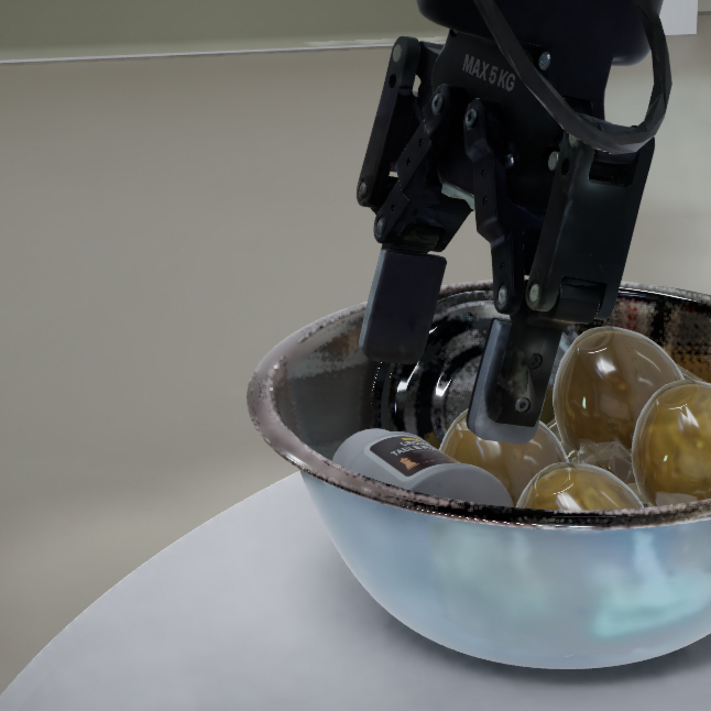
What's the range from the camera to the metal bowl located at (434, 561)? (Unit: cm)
Around 87.8 centimetres
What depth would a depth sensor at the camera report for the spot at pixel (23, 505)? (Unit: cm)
Around 273.4 centimetres
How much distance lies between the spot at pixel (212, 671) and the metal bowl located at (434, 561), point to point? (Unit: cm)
Around 9.0 centimetres
